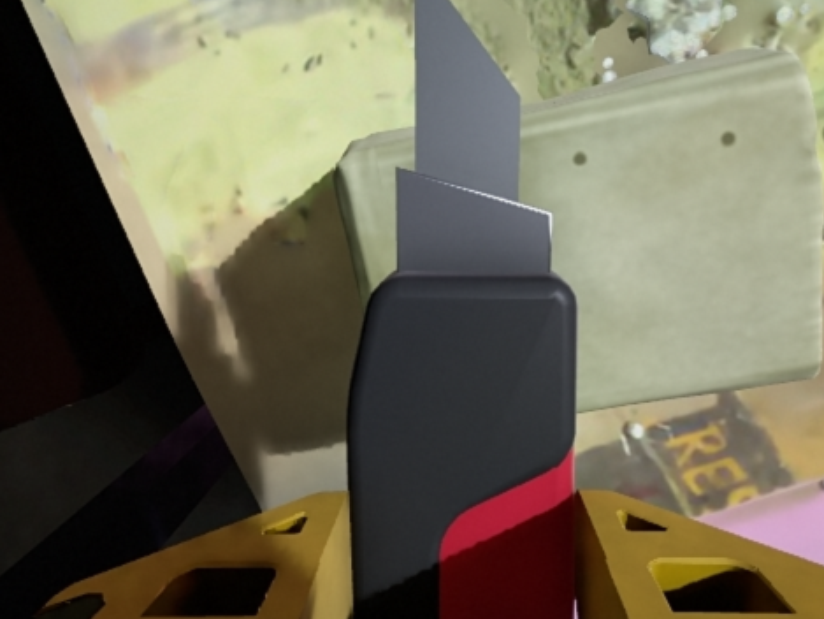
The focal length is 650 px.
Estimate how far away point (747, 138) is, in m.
0.115
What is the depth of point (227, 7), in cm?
20.0
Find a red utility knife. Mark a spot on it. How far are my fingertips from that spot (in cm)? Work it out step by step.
Where the fingertips would meet: pixel (463, 511), depth ≈ 9.3 cm
Red utility knife: pixel (426, 458), depth ≈ 8.6 cm
Ahead = object depth - fingertip depth = 8.6 - 9.3 = -0.7 cm
Right of the fingertips ≈ -0.5 cm
Down from the fingertips ≈ -0.9 cm
Total distance = √(ahead² + right² + down²) = √((-0.7)² + (-0.5)² + (-0.9)²) = 1.2 cm
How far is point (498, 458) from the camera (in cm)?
8.6
